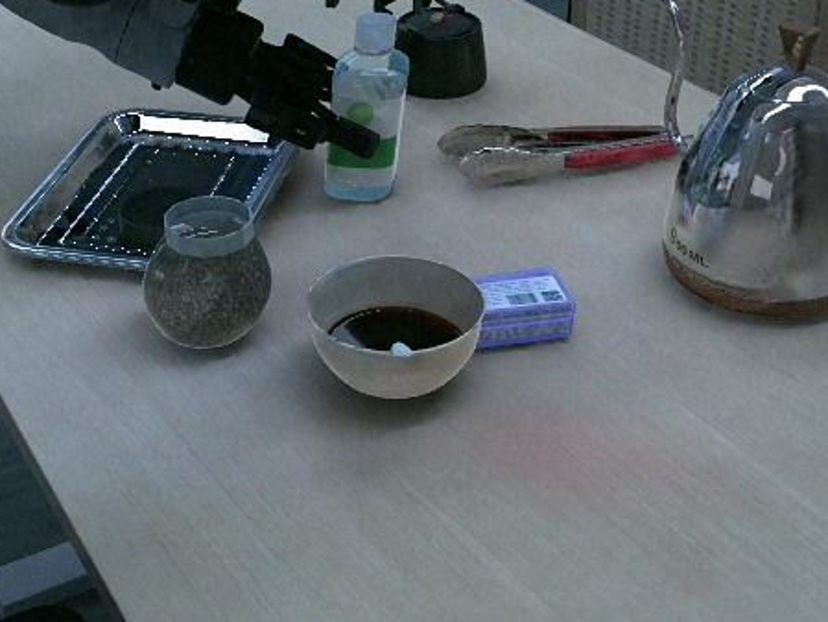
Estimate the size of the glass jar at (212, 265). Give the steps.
True size ≈ 10.8 cm
Opposite edges: (186, 346), (235, 199)
Apparent size = √((235 - 186)² + (346 - 199)²) = 155 px
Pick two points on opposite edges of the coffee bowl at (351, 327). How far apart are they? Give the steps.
True size ≈ 11.6 cm
Opposite edges: (304, 303), (475, 346)
Apparent size = √((475 - 304)² + (346 - 303)²) = 176 px
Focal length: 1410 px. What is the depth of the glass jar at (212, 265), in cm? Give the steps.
Depth = focal length × true size / apparent size = 1410 × 10.8 / 155 = 98.2 cm
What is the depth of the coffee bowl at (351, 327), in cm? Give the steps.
Depth = focal length × true size / apparent size = 1410 × 11.6 / 176 = 92.9 cm
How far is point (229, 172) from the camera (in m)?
1.200
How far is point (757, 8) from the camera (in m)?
1.959
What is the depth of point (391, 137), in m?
1.126
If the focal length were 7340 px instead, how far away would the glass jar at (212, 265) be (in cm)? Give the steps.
Depth = focal length × true size / apparent size = 7340 × 10.8 / 155 = 511.4 cm
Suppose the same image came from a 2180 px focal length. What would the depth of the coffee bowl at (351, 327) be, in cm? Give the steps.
Depth = focal length × true size / apparent size = 2180 × 11.6 / 176 = 143.7 cm
